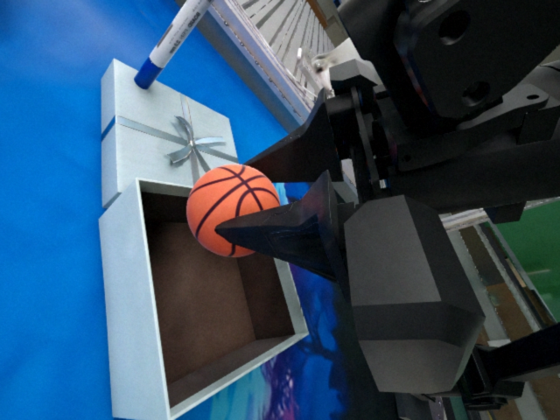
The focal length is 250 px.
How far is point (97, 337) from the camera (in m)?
0.179
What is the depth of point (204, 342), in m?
0.235
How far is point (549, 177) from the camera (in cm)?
9.6
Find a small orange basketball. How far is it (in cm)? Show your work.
Position in the image: (210, 196)
Edges: (207, 249), (252, 168)
Apparent size = sqrt((252 - 207)^2 + (249 - 168)^2) = 93 px
True size: about 5.6 cm
Depth = focal length * true size / apparent size = 250 * 5.6 / 93 = 15.1 cm
